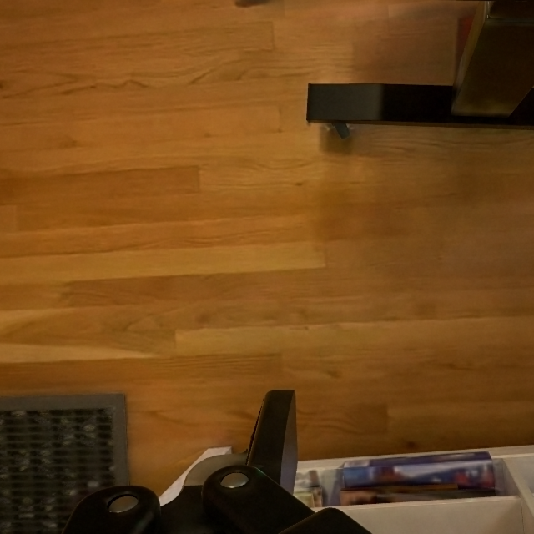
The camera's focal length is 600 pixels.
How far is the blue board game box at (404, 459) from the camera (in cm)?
105.5
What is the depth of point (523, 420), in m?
1.22
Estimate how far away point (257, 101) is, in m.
1.26
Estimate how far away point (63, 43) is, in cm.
130.1
